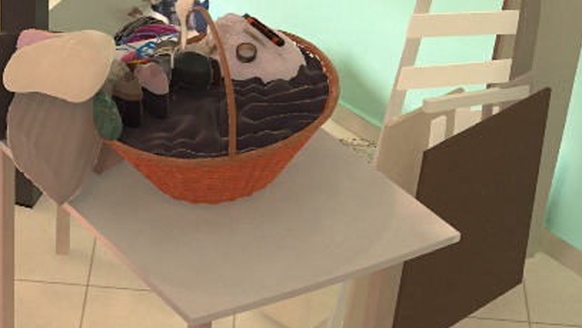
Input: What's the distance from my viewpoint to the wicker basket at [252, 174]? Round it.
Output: approximately 14 feet
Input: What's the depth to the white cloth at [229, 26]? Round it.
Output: approximately 15 feet
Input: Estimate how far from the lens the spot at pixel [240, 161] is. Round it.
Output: approximately 14 feet
